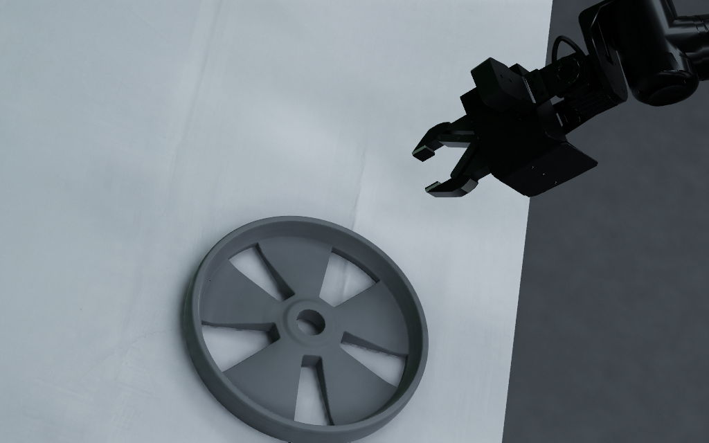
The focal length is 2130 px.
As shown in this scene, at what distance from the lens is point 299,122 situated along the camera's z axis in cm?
266.7

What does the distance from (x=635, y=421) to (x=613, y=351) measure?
0.424ft

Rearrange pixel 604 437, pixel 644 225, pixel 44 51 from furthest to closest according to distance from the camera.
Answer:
pixel 644 225
pixel 604 437
pixel 44 51

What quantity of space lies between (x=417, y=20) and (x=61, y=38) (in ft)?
1.609

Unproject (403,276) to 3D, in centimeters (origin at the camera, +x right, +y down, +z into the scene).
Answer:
(5.8, 6.6, 253.9)

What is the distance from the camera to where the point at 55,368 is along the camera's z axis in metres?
2.372

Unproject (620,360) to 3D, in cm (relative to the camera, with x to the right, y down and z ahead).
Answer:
(44.2, 23.2, 353.7)

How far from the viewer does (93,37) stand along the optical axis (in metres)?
2.639

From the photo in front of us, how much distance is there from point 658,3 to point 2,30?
31.65 inches

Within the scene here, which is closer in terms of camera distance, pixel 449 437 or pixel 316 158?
pixel 449 437

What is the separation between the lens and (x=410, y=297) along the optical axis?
253.0 cm

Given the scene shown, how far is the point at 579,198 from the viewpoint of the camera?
3.700 metres

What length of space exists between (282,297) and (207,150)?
0.710ft

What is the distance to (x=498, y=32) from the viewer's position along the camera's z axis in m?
2.856

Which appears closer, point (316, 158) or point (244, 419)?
point (244, 419)

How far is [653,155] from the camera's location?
380.9 centimetres

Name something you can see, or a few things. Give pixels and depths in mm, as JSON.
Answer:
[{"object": "gray spoked wheel", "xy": [358, 417], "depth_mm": 2443}]

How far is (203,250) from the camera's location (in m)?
2.519
